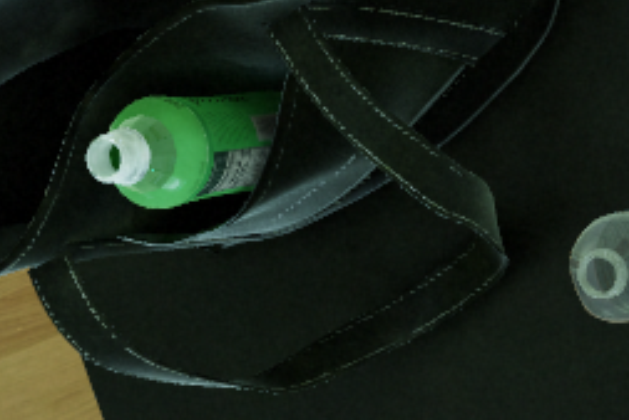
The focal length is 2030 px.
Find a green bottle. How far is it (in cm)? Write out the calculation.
Pixel: (152, 160)
Endpoints: (181, 97), (188, 200)
Apparent span = √((188 − 181)² + (200 − 97)²) = 103 px
True span ≈ 6.0 cm
Depth = focal length × true span / apparent span = 2030 × 6.0 / 103 = 118.3 cm
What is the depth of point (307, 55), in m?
1.16
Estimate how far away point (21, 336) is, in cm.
208.3
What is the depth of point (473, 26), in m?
1.33
